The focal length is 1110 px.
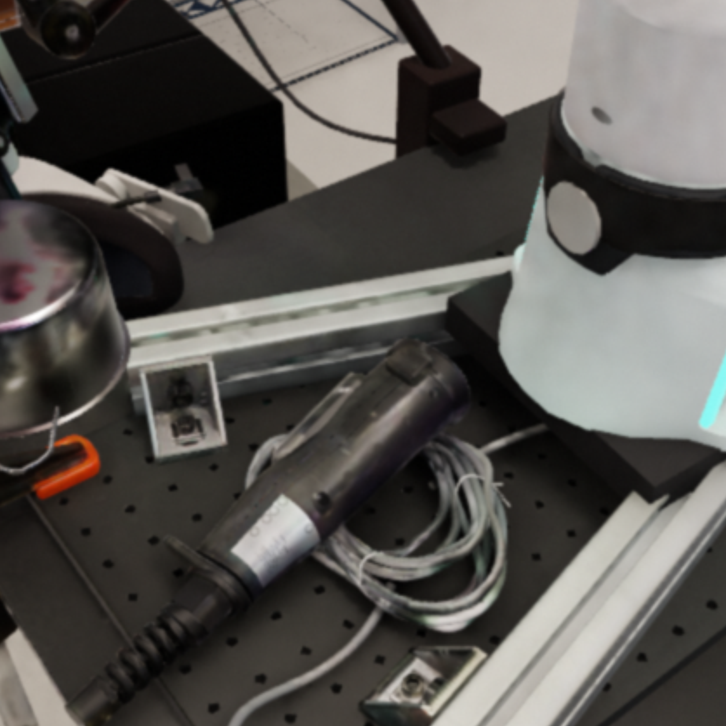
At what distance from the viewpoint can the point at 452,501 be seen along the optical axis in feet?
1.873

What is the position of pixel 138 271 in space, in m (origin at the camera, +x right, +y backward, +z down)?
(-0.139, -0.702, -0.056)

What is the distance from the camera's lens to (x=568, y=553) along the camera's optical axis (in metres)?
0.571

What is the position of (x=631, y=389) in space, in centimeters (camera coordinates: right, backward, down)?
(13.3, -54.7, 1.4)

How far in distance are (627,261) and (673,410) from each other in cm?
8.7

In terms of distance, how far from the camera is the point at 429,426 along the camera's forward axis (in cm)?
57.3

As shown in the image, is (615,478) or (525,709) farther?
(615,478)

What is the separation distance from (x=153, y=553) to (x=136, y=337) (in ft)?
0.422

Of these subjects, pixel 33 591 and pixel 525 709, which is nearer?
pixel 525 709

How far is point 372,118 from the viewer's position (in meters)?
2.208

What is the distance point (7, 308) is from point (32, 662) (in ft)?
3.308

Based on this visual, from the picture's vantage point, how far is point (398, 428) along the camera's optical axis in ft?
1.845

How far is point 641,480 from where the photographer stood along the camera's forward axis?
1.777 ft

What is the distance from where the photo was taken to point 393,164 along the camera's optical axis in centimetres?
85.4

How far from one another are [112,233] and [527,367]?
25.0cm

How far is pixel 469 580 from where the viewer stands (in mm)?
558
